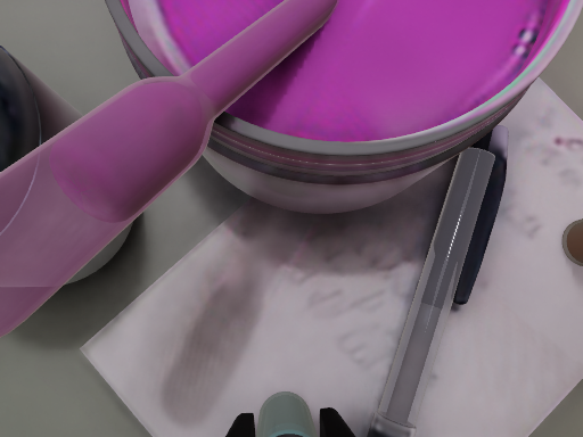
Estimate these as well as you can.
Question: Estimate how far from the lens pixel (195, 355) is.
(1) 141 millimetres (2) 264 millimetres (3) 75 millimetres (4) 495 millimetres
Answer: 1

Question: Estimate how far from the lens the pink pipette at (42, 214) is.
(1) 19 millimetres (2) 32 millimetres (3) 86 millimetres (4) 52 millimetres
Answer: 4

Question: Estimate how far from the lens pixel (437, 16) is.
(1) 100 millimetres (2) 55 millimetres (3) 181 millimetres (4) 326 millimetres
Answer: 1

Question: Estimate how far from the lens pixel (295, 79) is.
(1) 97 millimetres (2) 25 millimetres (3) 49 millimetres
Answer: 1

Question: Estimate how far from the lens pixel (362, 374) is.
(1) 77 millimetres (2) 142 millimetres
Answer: 2

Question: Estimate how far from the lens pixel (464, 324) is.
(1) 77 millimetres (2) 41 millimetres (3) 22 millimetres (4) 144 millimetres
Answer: 4

